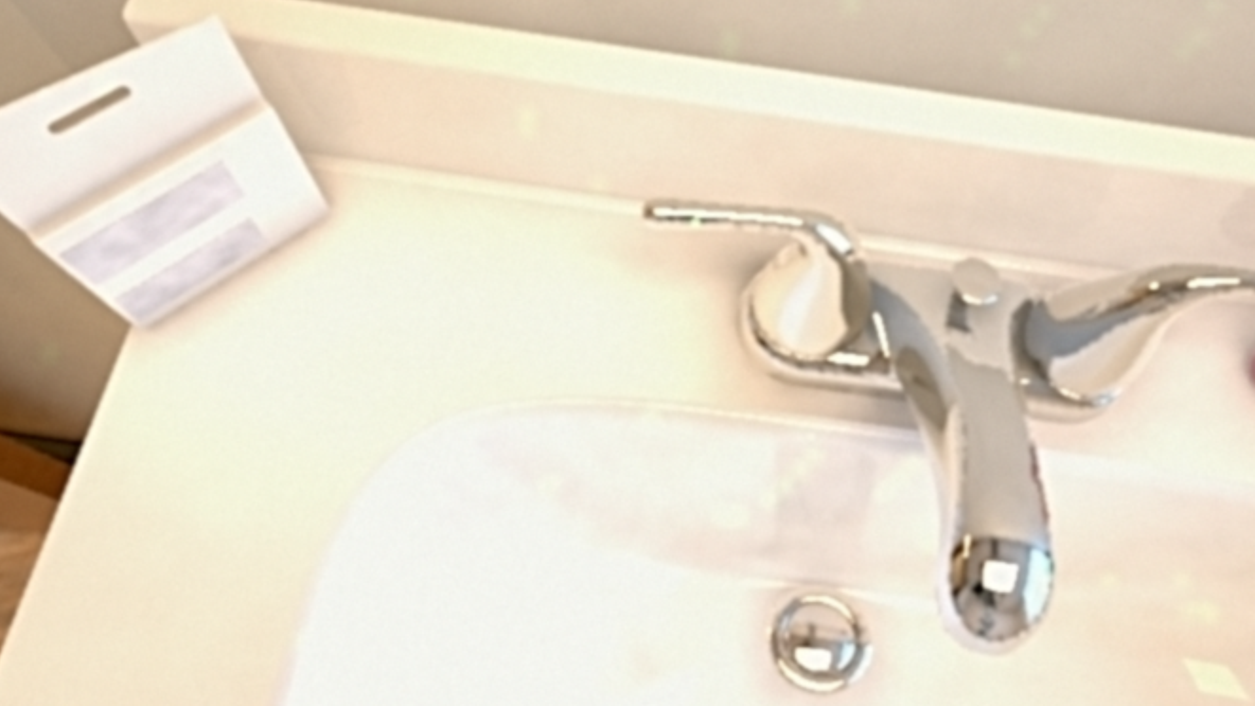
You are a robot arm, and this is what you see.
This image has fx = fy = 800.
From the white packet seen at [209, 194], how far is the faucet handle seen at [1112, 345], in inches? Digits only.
12.0
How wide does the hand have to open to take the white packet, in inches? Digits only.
3.2
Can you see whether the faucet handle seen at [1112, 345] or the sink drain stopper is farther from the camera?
sink drain stopper
